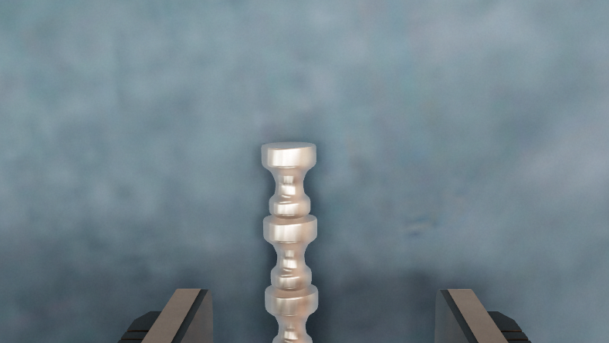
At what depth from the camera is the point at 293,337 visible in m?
0.163

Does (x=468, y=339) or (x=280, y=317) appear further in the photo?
(x=280, y=317)

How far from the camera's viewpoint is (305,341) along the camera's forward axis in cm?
16.3

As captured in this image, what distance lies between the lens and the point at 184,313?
0.137 m

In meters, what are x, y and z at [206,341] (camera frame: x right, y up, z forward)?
(-0.020, -0.034, 0.148)

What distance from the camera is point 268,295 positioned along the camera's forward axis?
0.161 meters

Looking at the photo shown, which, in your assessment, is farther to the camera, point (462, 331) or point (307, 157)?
point (307, 157)

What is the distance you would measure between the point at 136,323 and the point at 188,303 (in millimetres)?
11

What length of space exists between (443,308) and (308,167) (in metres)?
0.041

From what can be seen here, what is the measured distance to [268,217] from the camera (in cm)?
16.2

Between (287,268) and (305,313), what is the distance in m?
0.011

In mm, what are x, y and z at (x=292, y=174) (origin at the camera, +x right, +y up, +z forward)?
(-2, -1, 156)

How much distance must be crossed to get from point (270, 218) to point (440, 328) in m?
0.043

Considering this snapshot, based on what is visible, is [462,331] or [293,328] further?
[293,328]

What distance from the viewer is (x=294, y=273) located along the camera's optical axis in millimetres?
160

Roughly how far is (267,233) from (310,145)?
0.021 m

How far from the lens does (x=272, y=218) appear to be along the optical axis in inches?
6.36

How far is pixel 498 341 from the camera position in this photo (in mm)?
122

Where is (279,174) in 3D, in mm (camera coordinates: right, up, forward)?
(-5, -1, 157)

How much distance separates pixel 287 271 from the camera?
0.160 metres
